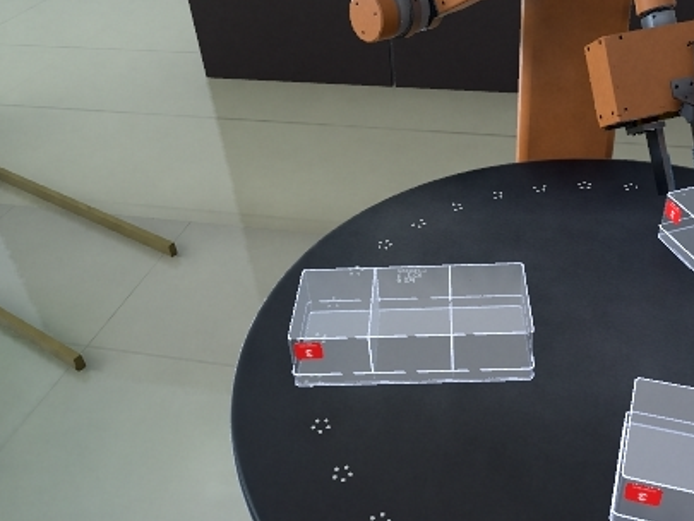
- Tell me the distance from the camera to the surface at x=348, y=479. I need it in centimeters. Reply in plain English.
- 57.1 cm or so.
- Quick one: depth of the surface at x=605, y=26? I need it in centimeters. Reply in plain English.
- I'd say 96.9 cm.
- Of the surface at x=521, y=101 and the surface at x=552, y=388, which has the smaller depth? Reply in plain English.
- Going with the surface at x=552, y=388.
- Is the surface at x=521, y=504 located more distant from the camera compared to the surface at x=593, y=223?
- no
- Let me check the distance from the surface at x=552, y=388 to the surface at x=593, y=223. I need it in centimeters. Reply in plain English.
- Somewhere around 26.0 cm.
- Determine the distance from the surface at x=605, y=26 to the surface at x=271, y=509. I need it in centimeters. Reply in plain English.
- I get 75.8 cm.
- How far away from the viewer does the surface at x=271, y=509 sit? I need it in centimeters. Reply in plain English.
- I'd say 55.8 cm.
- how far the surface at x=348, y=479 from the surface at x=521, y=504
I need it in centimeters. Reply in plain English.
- Somewhere around 13.3 cm.
